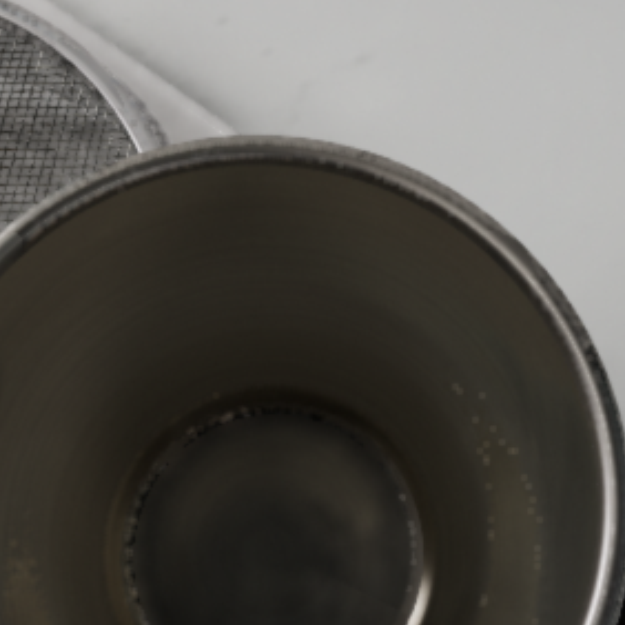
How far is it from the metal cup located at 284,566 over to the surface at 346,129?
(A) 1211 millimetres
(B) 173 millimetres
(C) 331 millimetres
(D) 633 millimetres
B

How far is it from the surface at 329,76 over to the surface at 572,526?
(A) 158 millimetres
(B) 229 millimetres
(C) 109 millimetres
B

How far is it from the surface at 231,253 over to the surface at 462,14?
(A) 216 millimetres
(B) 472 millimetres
A

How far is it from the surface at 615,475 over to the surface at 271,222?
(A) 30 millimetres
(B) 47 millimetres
B

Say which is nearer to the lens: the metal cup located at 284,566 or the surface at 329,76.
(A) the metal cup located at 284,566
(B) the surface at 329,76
A

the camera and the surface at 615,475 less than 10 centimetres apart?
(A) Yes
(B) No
A

